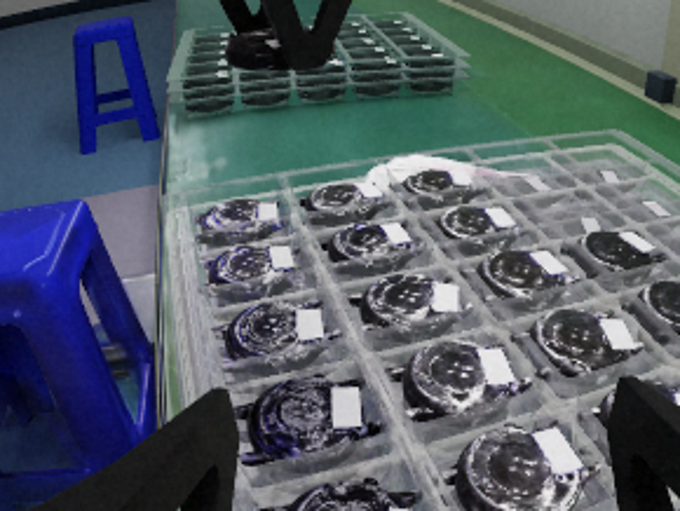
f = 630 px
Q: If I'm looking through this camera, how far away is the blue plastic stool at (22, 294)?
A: 0.772 metres
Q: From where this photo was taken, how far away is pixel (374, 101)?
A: 0.682 metres
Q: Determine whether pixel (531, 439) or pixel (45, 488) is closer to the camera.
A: pixel (531, 439)
